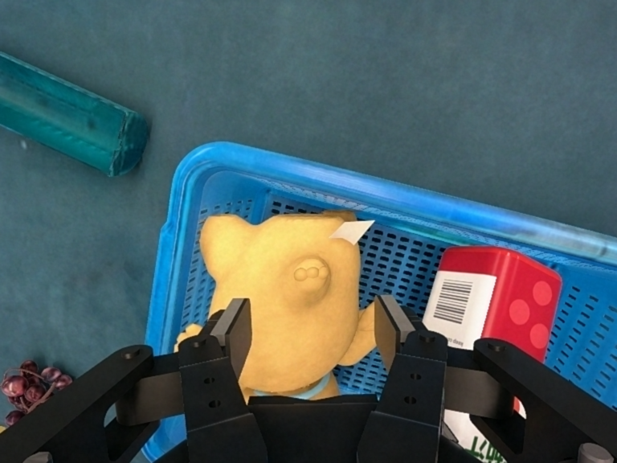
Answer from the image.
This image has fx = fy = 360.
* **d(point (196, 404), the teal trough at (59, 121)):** 36.5 centimeters
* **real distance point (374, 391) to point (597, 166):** 28.2 centimeters
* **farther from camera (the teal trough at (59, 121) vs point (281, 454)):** The teal trough at (59, 121)
